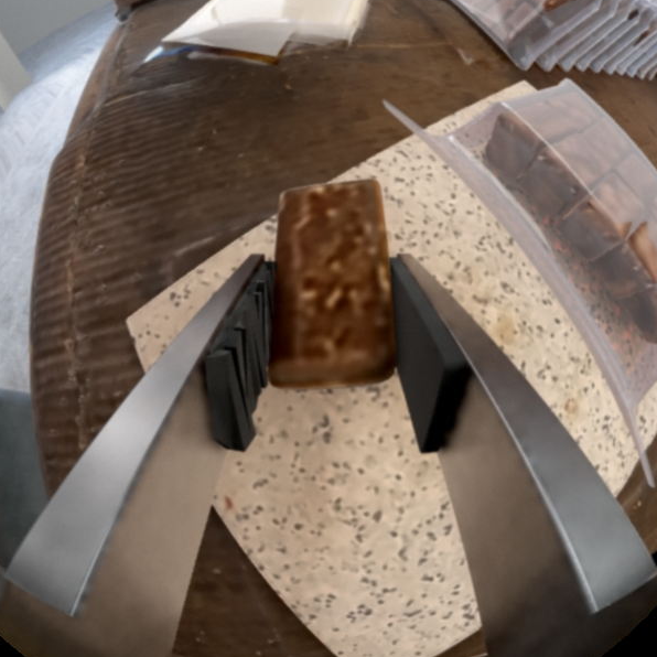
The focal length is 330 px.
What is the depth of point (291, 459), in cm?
10.7
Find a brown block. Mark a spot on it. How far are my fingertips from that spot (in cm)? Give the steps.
Where the fingertips would meet: at (330, 290), depth ≈ 8.7 cm
Brown block: at (329, 303), depth ≈ 7.5 cm
Ahead = object depth - fingertip depth = 7.5 - 8.7 = -1.2 cm
Right of the fingertips ≈ -0.1 cm
Down from the fingertips ≈ 0.3 cm
Distance = √(ahead² + right² + down²) = √((-1.2)² + (-0.1)² + 0.3²) = 1.2 cm
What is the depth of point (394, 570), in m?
0.09
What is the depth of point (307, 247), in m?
0.08
